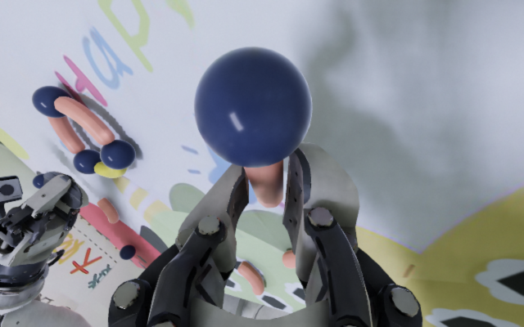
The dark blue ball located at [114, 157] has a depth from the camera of 0.251 meters.
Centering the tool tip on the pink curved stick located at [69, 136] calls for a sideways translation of 0.256 meters left.
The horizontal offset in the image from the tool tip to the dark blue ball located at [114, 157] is 0.167 meters left.
